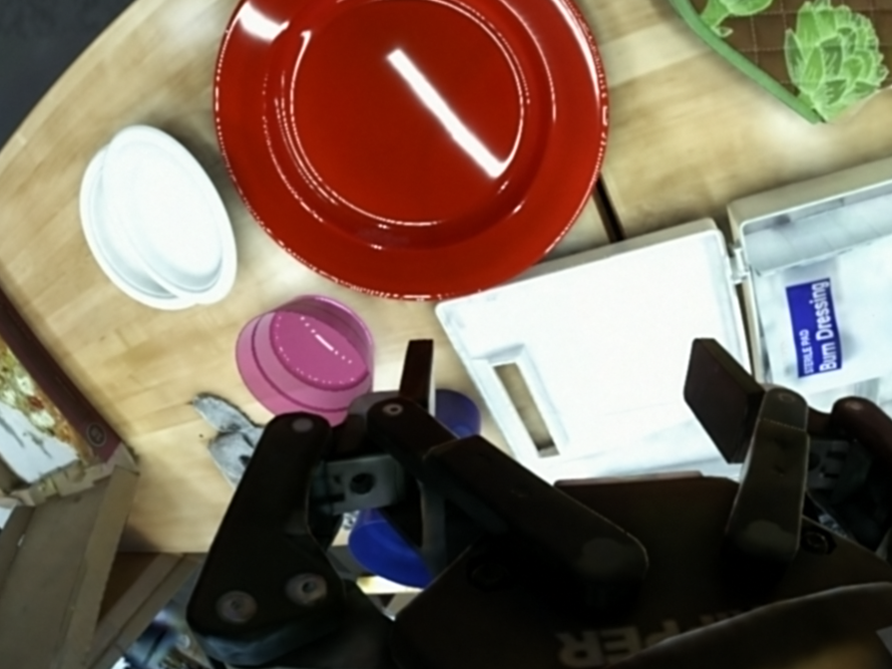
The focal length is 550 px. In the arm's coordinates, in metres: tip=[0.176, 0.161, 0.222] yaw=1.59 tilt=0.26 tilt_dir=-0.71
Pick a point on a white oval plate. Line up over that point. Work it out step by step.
White oval plate: at (190, 240)
Spot straight below the gripper: (559, 169)
Error right in the picture ≈ -0.276 m
Error up in the picture ≈ -0.063 m
Picture right, in the arm's axes = (cos(yaw), sin(yaw)) = (cos(1.59), sin(1.59)) = (-0.019, 1.000)
Picture up, in the arm's axes = (-sin(yaw), cos(yaw)) = (-1.000, -0.019)
Move = error right × picture right + error up × picture up = -0.276 × (-0.019, 1.000) + (-0.063) × (-1.000, -0.019) = (0.068, -0.275) m
New position = tip + move = (0.176, 0.161) + (0.068, -0.275) = (0.244, -0.114) m
Length of the move = √(0.068² + (-0.275)²) = 0.283 m
Lined up already (within 0.02 m)? 0.283 ≥ 0.02, so no
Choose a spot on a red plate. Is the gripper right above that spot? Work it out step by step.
Red plate: at (377, 62)
Spot straight below the gripper: (559, 169)
Error right in the picture ≈ -0.118 m
Error up in the picture ≈ 0.062 m
Picture right, in the arm's axes = (cos(yaw), sin(yaw)) = (cos(1.59), sin(1.59)) = (-0.019, 1.000)
Picture up, in the arm's axes = (-sin(yaw), cos(yaw)) = (-1.000, -0.019)
Move = error right × picture right + error up × picture up = -0.118 × (-0.019, 1.000) + 0.062 × (-1.000, -0.019) = (-0.060, -0.119) m
New position = tip + move = (0.176, 0.161) + (-0.060, -0.119) = (0.116, 0.042) m
Length of the move = √((-0.060)² + (-0.119)²) = 0.133 m
Lined up (within 0.02 m)? 0.133 ≥ 0.02, so no
